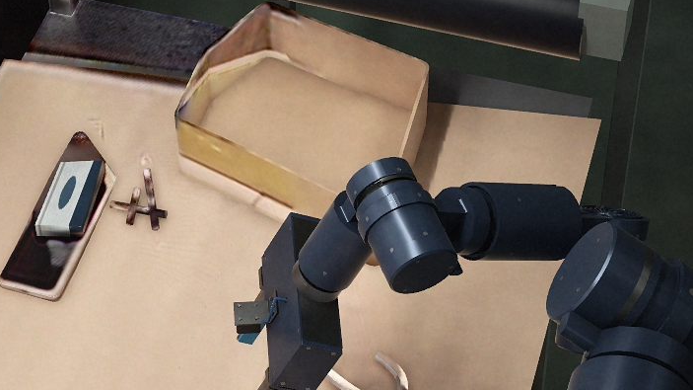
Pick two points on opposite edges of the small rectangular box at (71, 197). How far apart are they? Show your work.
Real size ≈ 5.4 cm
Endpoints: (49, 190), (93, 205)
Size in pixels = √((93 - 49)² + (205 - 190)²) = 46 px
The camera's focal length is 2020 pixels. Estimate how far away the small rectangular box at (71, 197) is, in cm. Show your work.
Distance from the camera = focal length · real size / size in pixels = 2020 · 5.4 / 46 = 237.1 cm
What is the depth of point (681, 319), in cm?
160.4
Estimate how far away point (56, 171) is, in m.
2.389
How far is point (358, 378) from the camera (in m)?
2.170
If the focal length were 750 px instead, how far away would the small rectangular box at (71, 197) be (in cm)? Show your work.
Distance from the camera = focal length · real size / size in pixels = 750 · 5.4 / 46 = 88.0 cm
